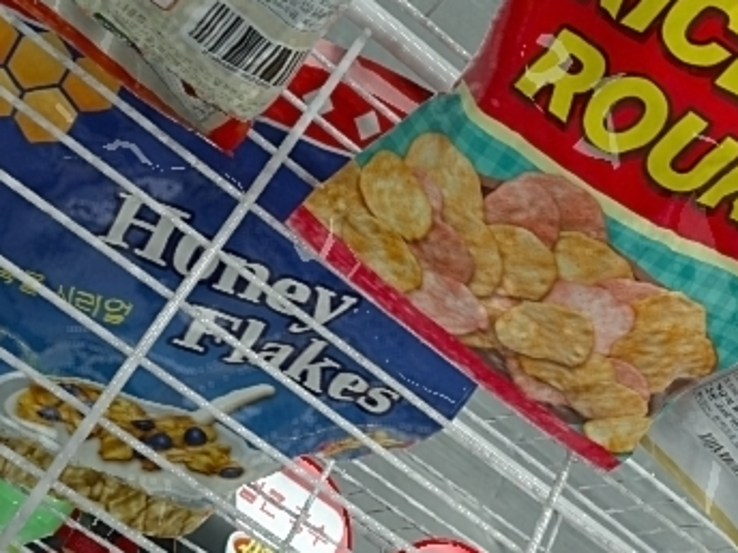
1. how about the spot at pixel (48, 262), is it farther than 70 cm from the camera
No
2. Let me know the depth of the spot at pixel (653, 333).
36.6 cm
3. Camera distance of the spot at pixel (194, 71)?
34.4 cm
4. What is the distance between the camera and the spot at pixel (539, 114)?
33.0 cm
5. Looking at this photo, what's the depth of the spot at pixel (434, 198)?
36.1 cm
